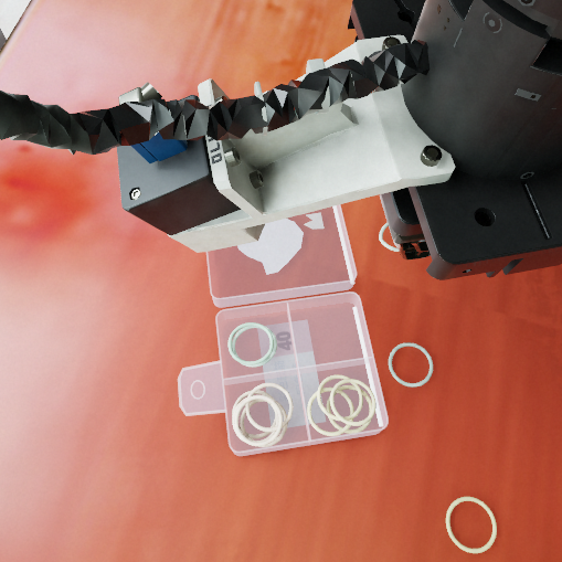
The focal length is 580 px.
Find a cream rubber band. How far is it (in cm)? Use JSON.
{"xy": [448, 528], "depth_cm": 23.5}
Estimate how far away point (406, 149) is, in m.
0.165
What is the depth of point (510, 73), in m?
0.132
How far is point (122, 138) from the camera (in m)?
0.142
